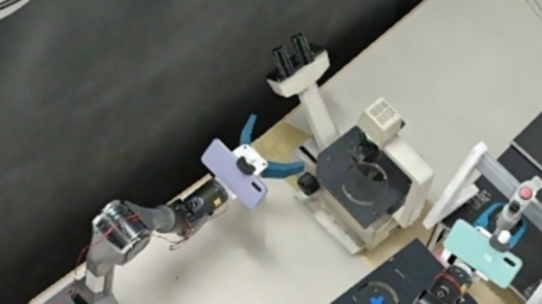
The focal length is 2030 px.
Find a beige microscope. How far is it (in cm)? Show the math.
Location: (332, 211)
Endpoints: (268, 73), (411, 222)
Size in pixels = √((411 − 268)² + (222 − 73)²) = 207 px
True size ≈ 41.7 cm
Distance from the camera = focal length × true size ÷ size in pixels = 2030 × 41.7 ÷ 207 = 408.9 cm
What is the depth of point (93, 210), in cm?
442.0
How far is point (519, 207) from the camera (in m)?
3.880
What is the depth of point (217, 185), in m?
4.066
